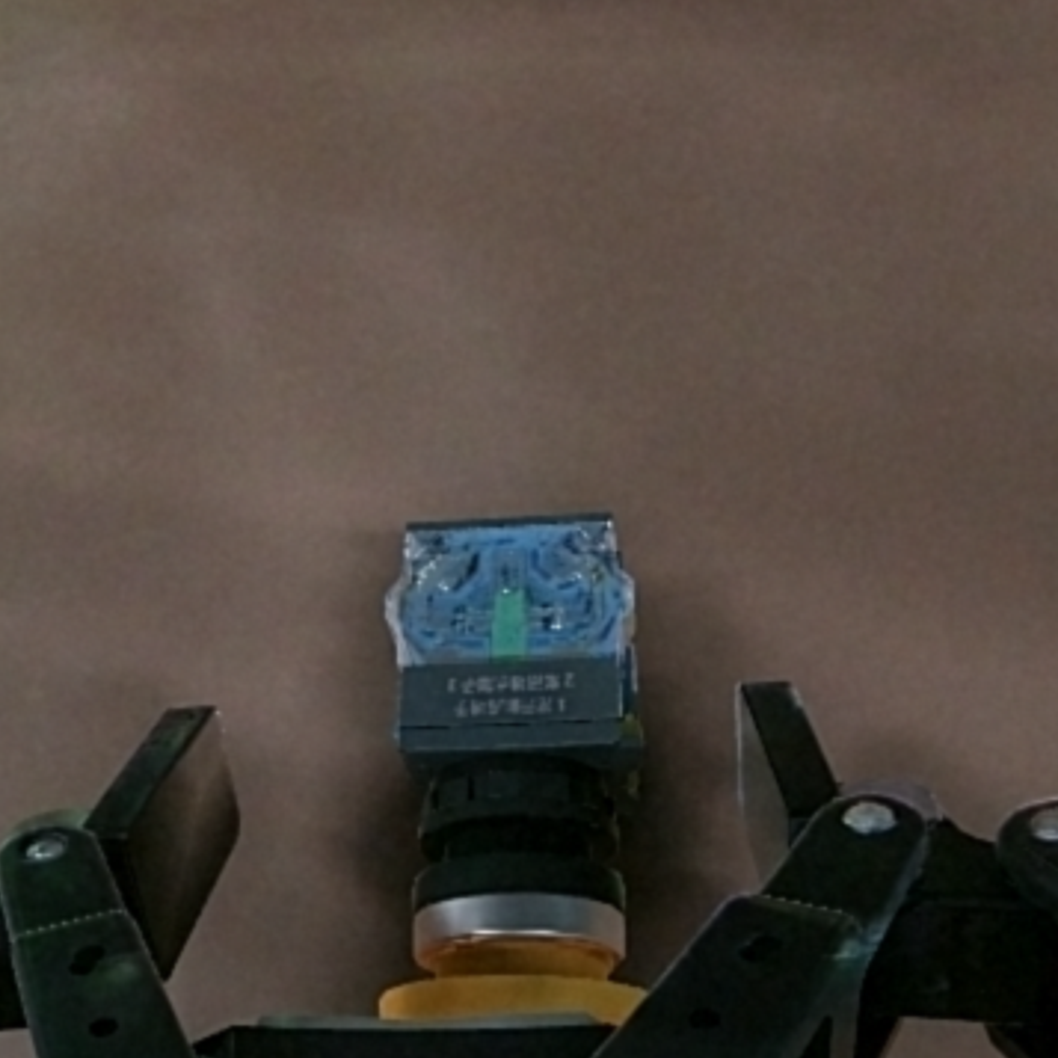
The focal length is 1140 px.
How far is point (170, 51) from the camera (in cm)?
31.7
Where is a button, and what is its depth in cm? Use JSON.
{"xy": [529, 810], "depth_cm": 14.5}
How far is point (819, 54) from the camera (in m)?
0.290
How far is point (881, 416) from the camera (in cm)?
21.8
